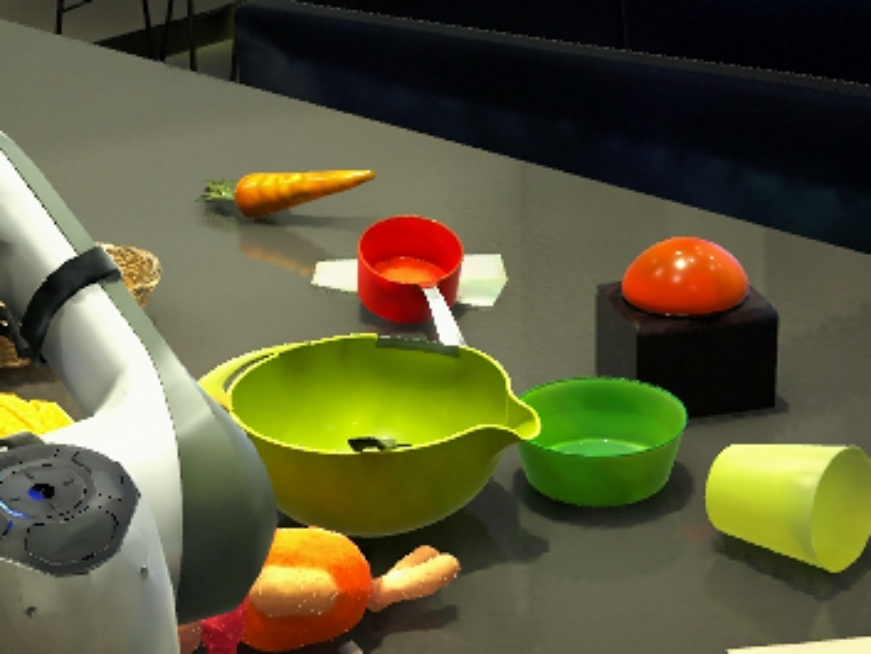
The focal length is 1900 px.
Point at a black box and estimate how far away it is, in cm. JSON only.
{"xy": [674, 339], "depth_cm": 134.6}
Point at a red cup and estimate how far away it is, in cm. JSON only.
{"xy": [393, 285], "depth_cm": 155.1}
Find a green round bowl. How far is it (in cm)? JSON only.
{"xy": [625, 442], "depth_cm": 134.1}
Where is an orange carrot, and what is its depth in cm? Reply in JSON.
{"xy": [272, 186], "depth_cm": 181.3}
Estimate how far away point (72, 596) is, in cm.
66.5
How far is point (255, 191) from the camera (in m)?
1.82
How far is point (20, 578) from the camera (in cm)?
66.4
